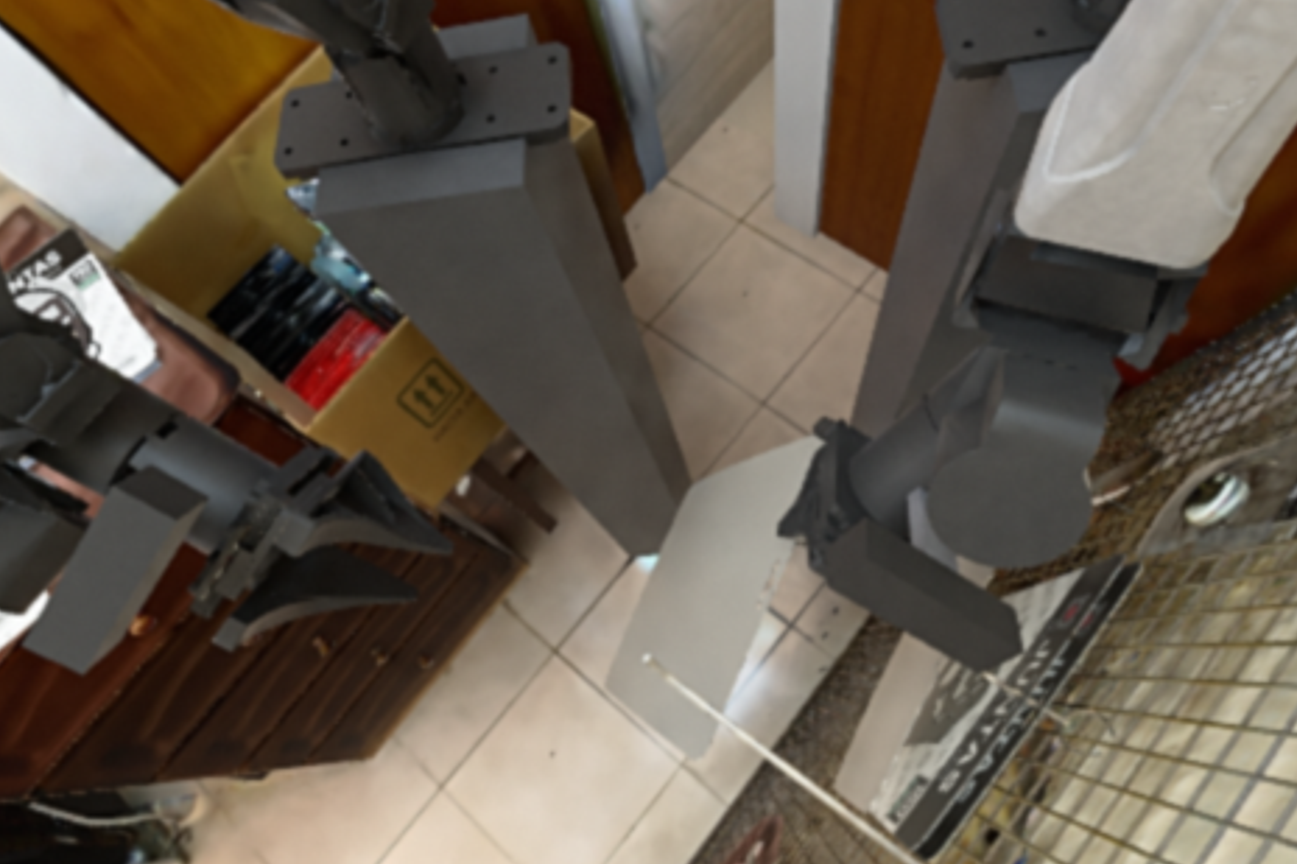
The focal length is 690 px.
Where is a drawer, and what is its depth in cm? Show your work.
Pixel: (412, 655)
Edges: (326, 762), (500, 554)
Size in the image = sqrt((500 - 326)^2 + (762 - 554)^2) = 271 px
Real size: about 47.1 cm
Depth = focal length * real size / size in the image = 690 * 47.1 / 271 = 119.9 cm
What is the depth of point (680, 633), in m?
0.568
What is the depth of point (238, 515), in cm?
34.1
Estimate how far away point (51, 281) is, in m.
0.704
